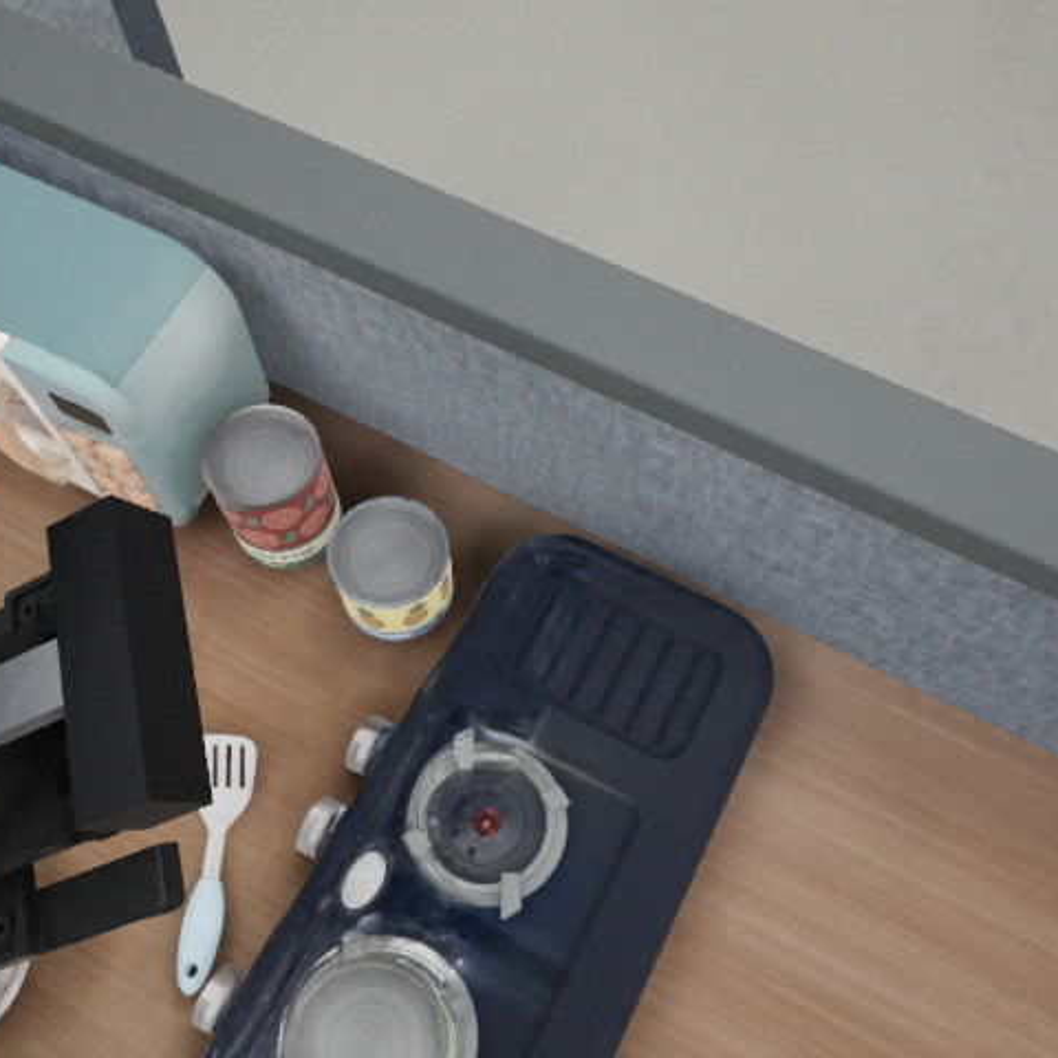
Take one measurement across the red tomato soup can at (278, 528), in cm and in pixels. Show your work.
Real size ≈ 6.0 cm
Edge pixels: (242, 548), (337, 496)
Size in pixels = √((337 − 242)² + (548 − 496)²) = 108 px
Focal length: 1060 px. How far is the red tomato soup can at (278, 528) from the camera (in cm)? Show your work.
Distance = focal length × real size ÷ size in pixels = 1060 × 6.0 ÷ 108 = 58.9 cm
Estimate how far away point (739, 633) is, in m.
0.55
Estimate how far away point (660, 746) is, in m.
0.53
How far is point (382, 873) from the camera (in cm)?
49.2
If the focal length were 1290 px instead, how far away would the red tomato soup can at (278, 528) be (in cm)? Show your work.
Distance = focal length × real size ÷ size in pixels = 1290 × 6.0 ÷ 108 = 71.7 cm
